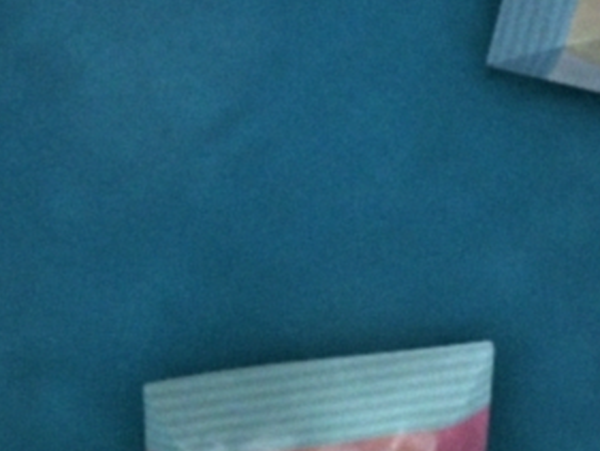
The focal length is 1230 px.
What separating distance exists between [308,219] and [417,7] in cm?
2.9

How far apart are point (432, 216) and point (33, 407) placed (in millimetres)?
57

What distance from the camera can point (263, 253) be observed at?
0.508 feet

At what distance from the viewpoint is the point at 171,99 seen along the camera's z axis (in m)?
0.153

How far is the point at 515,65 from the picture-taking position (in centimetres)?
14.5

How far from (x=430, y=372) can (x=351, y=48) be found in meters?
0.041

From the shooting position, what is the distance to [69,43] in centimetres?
15.3

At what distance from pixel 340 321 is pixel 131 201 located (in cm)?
3.0

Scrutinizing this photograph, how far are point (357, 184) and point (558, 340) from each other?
3.2cm

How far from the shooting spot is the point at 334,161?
0.153 m

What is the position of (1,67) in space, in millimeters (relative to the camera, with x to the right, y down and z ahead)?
(-37, -20, 153)

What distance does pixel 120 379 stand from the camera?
15.7 cm

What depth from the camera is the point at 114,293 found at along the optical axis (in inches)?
6.15

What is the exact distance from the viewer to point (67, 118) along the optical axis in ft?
0.505

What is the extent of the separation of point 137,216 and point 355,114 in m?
0.030

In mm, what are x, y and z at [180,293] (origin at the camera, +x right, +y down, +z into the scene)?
(-15, 9, 156)

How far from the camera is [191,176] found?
0.154 metres

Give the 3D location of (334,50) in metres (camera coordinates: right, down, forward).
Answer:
(0.004, -0.022, 0.151)
